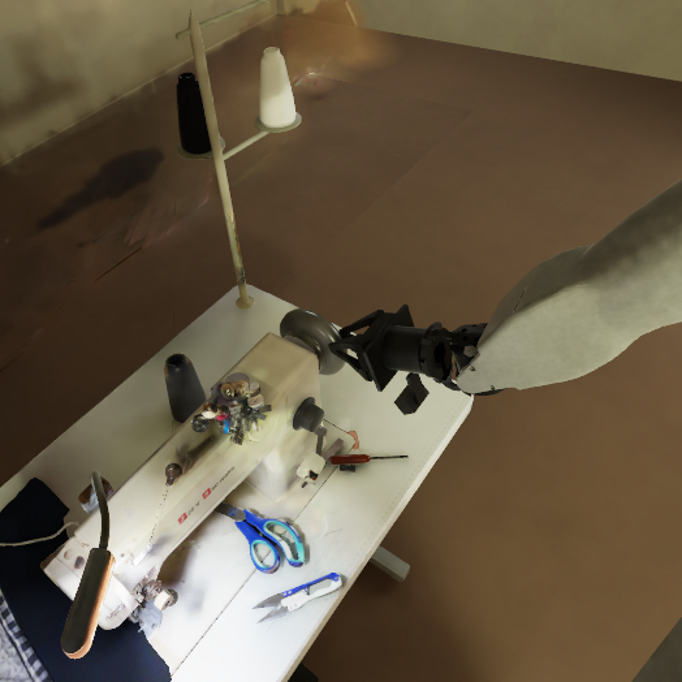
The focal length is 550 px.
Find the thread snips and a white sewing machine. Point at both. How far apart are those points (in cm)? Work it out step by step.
Thread snips: pixel (294, 603), depth ≈ 74.7 cm
White sewing machine: pixel (146, 530), depth ≈ 60.9 cm
Gap in the image plane ≈ 21.9 cm
Depth gap = 74.7 − 60.9 = 13.8 cm
Straight-line distance = √(gap in the image plane² + depth gap²) = √(21.9² + 13.8²) = 25.9 cm
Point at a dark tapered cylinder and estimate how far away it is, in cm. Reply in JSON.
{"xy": [189, 385], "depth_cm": 90.7}
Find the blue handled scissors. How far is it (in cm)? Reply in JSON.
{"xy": [262, 526], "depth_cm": 81.5}
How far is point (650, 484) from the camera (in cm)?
164.3
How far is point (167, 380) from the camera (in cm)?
90.0
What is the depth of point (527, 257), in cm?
236.3
